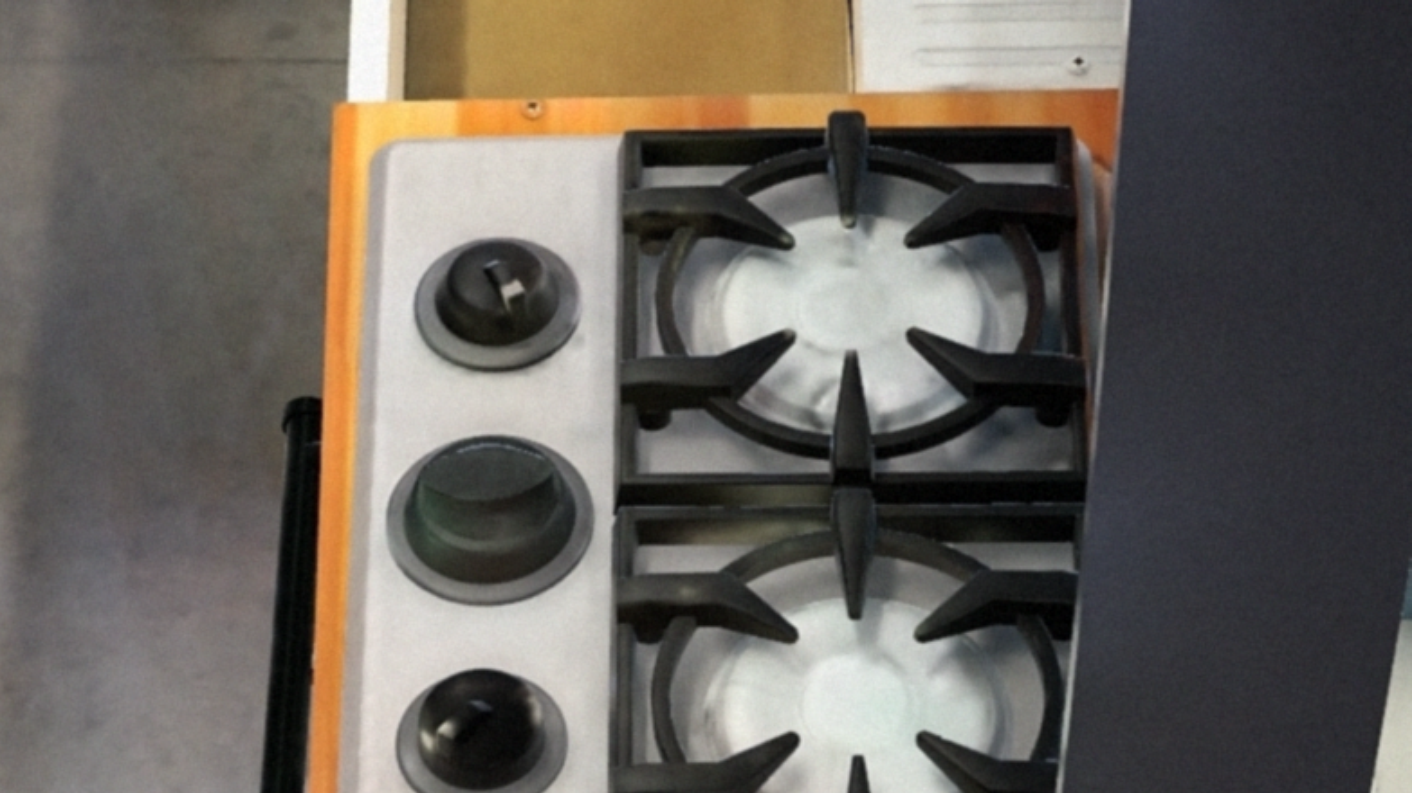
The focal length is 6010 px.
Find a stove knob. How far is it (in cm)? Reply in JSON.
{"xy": [507, 530], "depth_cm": 171.2}
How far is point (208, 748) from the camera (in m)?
2.403
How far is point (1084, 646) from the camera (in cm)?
148.5
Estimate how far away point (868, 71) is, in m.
1.851
